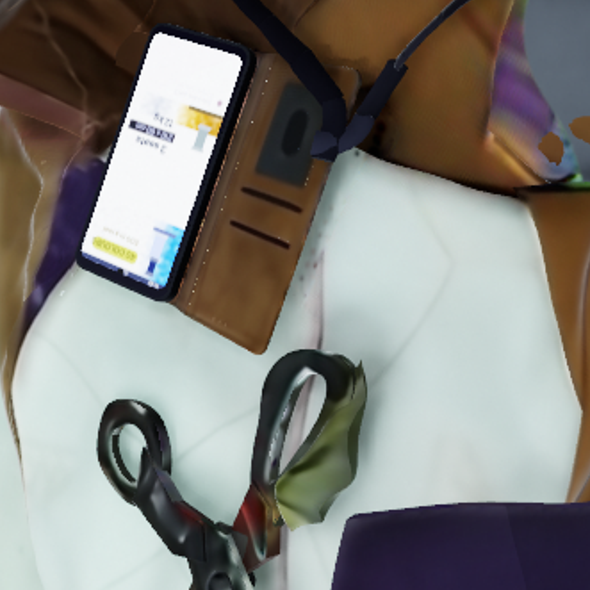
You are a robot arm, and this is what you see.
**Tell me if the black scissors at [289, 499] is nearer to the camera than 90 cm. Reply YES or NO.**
YES

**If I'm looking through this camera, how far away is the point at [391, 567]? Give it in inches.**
5.6 in, roughly.

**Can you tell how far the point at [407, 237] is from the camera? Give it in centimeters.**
Looks like 46.6 cm.

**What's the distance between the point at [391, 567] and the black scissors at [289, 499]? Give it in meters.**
About 0.323 m.

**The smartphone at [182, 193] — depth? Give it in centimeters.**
The smartphone at [182, 193] sits about 54.6 cm away.

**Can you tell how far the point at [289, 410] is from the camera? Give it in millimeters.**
Depth: 482 mm.

